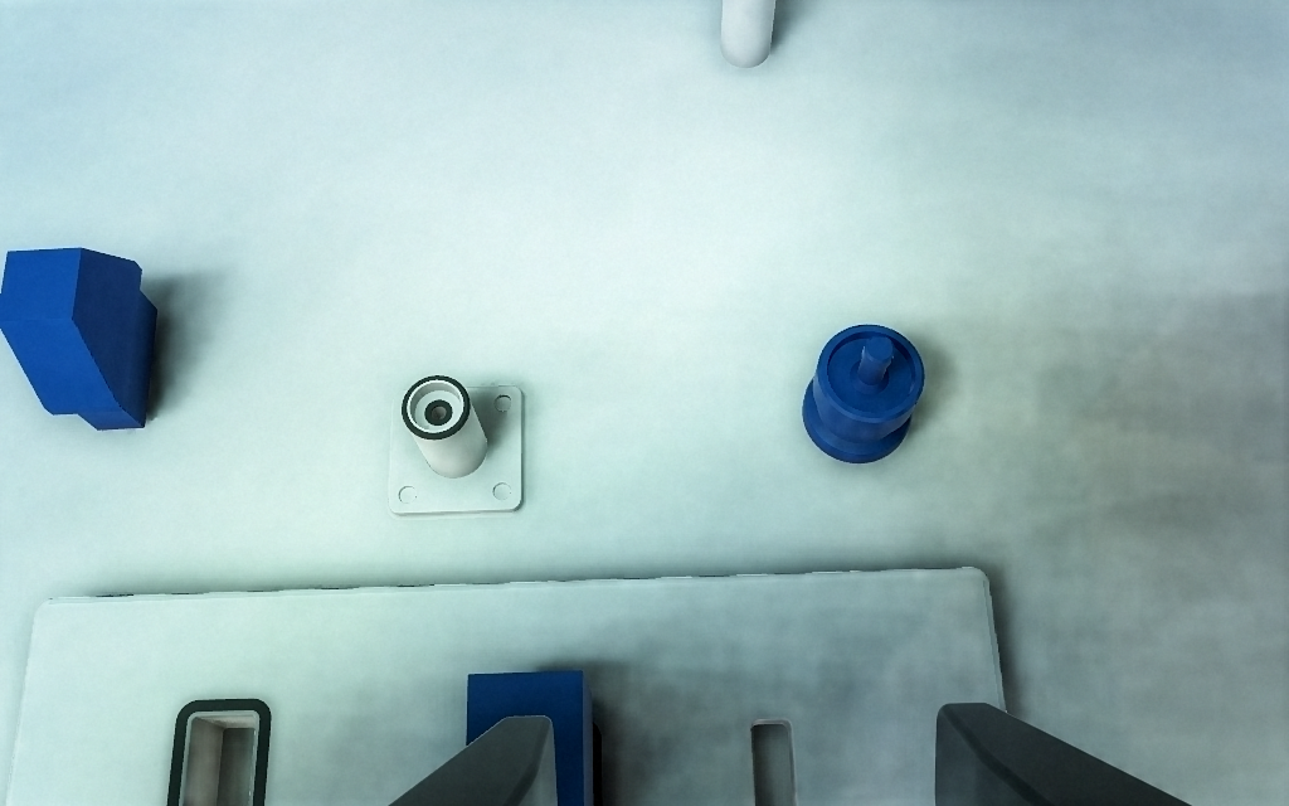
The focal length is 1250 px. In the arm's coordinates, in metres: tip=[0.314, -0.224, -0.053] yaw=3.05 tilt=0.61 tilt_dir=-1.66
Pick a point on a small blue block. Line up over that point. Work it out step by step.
Small blue block: at (88, 329)
Spot straight below the gripper: (729, 797)
Error right in the image ≈ -0.075 m
Error up in the image ≈ 0.055 m
Image right, in the arm's axes = (cos(yaw), sin(yaw)) = (cos(3.05), sin(3.05)) = (-0.996, 0.091)
Image up, in the arm's axes = (-sin(yaw), cos(yaw)) = (-0.091, -0.996)
Move = error right * image right + error up * image up = -0.075 * (-0.996, 0.091) + 0.055 * (-0.091, -0.996) = (0.070, -0.062) m
Target = tip + move = (0.314, -0.224) + (0.070, -0.062) = (0.384, -0.286) m
Distance to move = sqrt(0.070^2 + (-0.062)^2) = 0.094 m
Already lined up (within 0.02 m)? 0.094 >= 0.02, so no
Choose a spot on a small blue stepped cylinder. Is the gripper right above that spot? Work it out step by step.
Small blue stepped cylinder: at (837, 414)
Spot straight below the gripper: (729, 797)
Error right in the image ≈ 0.016 m
Error up in the image ≈ 0.044 m
Image right, in the arm's axes = (cos(yaw), sin(yaw)) = (cos(3.05), sin(3.05)) = (-0.996, 0.091)
Image up, in the arm's axes = (-sin(yaw), cos(yaw)) = (-0.091, -0.996)
Move = error right * image right + error up * image up = 0.016 * (-0.996, 0.091) + 0.044 * (-0.091, -0.996) = (-0.020, -0.042) m
Target = tip + move = (0.314, -0.224) + (-0.020, -0.042) = (0.294, -0.266) m
Distance to move = sqrt((-0.020)^2 + (-0.042)^2) = 0.047 m
Lined up (within 0.02 m)? 0.047 >= 0.02, so no
